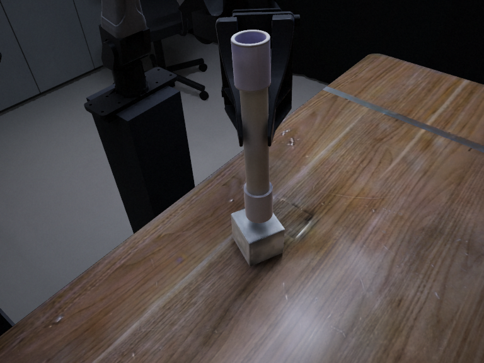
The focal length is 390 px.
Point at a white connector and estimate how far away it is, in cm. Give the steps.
Location: (253, 41)
Edges: (250, 29), (251, 92)
Size in the image = sqrt((251 - 250)^2 + (92 - 29)^2) = 63 px
Physical size ≈ 5.4 cm
Depth = focal length * physical size / size in the image = 390 * 5.4 / 63 = 33.4 cm
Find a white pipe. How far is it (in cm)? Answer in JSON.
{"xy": [253, 106], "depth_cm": 36.0}
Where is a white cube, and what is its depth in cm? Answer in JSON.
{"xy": [256, 247], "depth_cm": 48.2}
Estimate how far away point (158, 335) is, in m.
0.442
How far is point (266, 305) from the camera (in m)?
0.466
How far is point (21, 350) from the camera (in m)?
0.435
